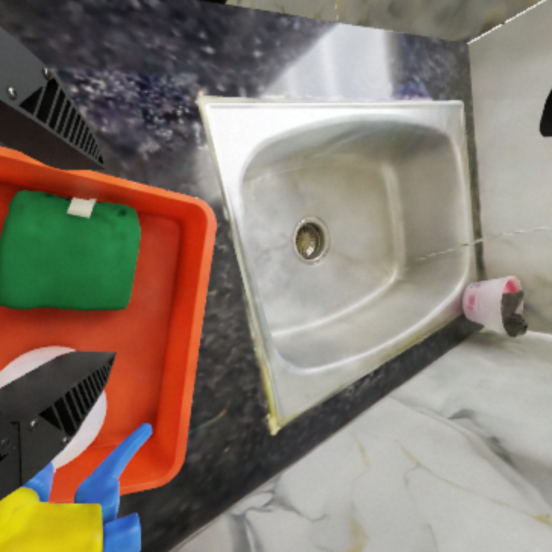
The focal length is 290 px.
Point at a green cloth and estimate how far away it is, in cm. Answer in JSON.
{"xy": [47, 241], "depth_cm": 24.4}
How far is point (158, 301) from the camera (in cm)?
33.4
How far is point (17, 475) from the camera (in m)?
0.092
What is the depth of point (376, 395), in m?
0.533
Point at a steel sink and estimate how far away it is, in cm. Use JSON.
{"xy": [379, 296], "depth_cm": 75.0}
